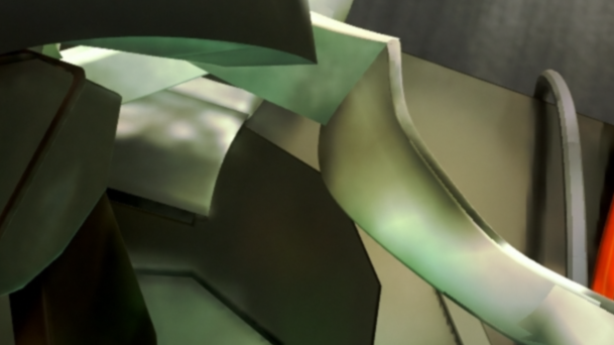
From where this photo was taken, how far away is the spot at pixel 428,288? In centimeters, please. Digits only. 24.3
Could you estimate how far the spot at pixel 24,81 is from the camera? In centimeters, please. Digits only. 11.4
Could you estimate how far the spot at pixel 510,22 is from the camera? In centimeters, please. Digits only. 138.1
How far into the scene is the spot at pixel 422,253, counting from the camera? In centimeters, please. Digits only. 15.5
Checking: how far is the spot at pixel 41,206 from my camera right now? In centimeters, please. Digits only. 13.8
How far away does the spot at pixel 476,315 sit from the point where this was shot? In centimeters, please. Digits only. 14.5
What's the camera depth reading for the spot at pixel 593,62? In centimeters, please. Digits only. 136.5
